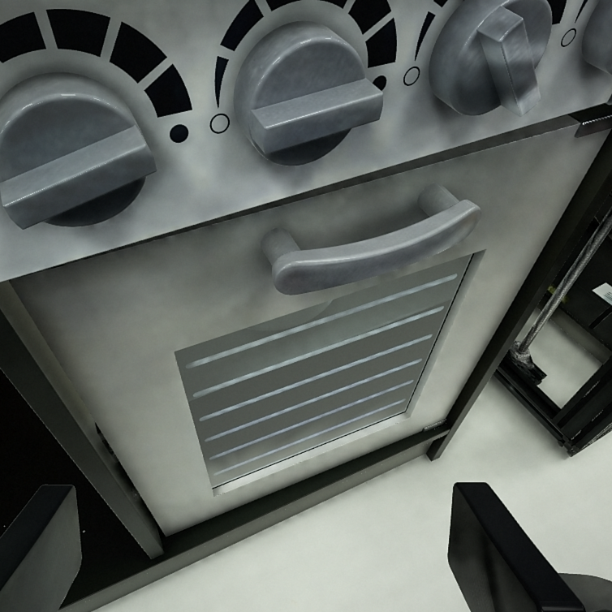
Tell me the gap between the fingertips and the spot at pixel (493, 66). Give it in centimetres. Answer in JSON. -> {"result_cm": 15.2}
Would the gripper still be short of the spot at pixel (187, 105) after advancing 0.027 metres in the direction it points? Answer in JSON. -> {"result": true}
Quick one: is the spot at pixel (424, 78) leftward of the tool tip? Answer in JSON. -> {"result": false}
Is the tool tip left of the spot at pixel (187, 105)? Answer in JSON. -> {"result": false}
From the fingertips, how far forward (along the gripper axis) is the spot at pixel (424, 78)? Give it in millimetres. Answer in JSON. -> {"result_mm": 73}
